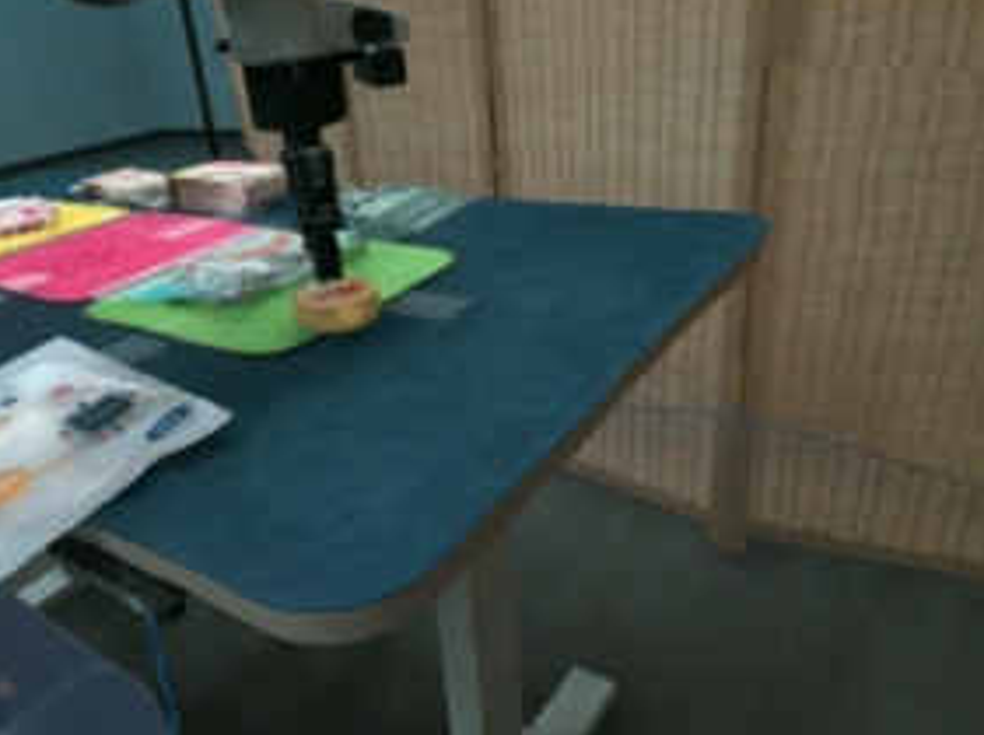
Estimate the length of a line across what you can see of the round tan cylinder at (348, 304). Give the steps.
True span ≈ 7.6 cm
Edges: (290, 304), (380, 304)
Span in pixels = 380 - 290 = 90 px
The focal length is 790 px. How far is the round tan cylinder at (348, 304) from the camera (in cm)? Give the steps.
Distance from the camera = focal length × true span / span in pixels = 790 × 7.6 / 90 = 66.7 cm
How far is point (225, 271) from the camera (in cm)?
76.6
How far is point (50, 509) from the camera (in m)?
0.467
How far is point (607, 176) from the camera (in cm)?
134.3
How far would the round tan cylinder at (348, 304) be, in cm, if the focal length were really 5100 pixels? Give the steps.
Distance from the camera = focal length × true span / span in pixels = 5100 × 7.6 / 90 = 430.7 cm
